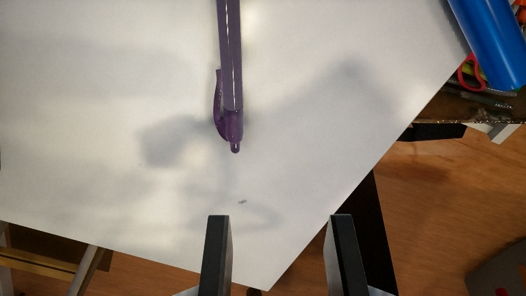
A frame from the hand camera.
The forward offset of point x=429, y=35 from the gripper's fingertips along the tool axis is 8.6 cm.
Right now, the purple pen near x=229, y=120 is 8.6 cm from the gripper tips.
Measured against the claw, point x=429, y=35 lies right.
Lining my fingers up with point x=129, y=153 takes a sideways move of 8.9 cm left.
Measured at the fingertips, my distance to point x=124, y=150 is 14.3 cm.
